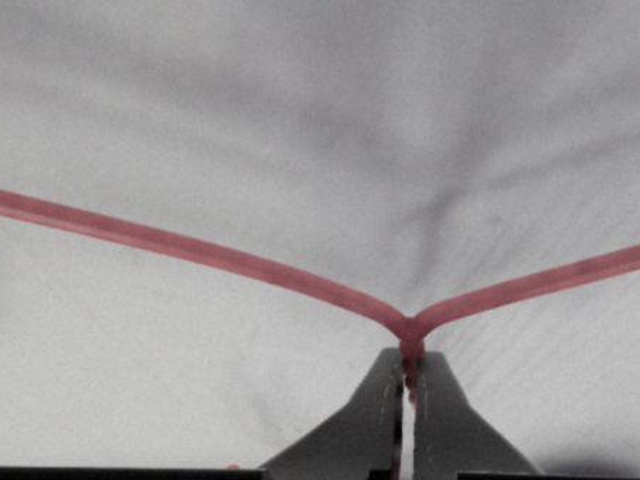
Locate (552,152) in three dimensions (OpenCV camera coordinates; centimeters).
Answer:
(4.3, -1.6, 13.1)

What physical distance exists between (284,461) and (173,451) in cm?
15.7

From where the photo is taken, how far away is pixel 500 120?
0.13m

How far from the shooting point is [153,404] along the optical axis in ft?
0.70

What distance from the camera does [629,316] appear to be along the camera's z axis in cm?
16.4

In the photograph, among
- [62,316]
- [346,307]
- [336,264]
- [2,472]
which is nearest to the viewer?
[2,472]

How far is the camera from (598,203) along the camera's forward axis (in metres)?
0.14

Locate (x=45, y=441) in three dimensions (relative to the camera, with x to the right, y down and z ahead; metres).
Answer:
(-0.084, 0.062, 0.237)

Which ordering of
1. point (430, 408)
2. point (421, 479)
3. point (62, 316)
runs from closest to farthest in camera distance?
point (421, 479), point (430, 408), point (62, 316)

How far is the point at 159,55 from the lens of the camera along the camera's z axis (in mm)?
125

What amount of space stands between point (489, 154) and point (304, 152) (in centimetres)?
3.4

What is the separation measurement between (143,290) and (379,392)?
7.8cm

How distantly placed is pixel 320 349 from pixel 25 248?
0.233ft

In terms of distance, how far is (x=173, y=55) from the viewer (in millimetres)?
125

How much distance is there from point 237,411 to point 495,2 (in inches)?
5.62

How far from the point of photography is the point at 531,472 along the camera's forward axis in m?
0.08

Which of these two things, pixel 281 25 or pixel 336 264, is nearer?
pixel 281 25

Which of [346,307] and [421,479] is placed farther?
[346,307]

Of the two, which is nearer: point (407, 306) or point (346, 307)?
point (346, 307)

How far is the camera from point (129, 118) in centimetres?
13.6

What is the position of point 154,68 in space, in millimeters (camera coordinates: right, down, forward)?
(-27, -29, 127)

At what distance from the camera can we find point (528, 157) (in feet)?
0.43

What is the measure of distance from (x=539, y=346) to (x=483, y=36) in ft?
0.29
